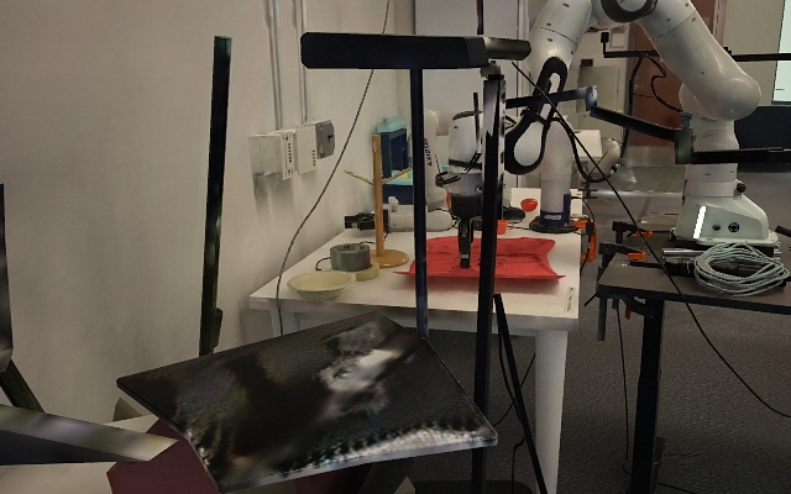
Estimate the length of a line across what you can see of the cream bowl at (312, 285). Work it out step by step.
Physical size ≈ 13.8 cm
Opposite edges: (288, 285), (347, 285)
Size in the image = 347 - 288 = 59 px
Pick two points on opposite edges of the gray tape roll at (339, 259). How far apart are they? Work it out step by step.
Physical size ≈ 10.2 cm
Opposite edges: (330, 257), (370, 257)
Size in the image = 370 - 330 = 40 px
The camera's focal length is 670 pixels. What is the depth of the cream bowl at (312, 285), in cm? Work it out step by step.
Depth = focal length · physical size / size in the image = 670 · 13.8 / 59 = 156.7 cm
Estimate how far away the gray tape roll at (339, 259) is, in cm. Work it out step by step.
Depth = focal length · physical size / size in the image = 670 · 10.2 / 40 = 170.8 cm
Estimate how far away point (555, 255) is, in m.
1.86
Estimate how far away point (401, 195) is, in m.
2.62
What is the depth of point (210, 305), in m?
1.11
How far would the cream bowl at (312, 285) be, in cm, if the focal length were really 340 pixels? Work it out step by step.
Depth = focal length · physical size / size in the image = 340 · 13.8 / 59 = 79.5 cm
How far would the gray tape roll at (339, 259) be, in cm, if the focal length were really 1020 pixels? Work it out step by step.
Depth = focal length · physical size / size in the image = 1020 · 10.2 / 40 = 260.1 cm
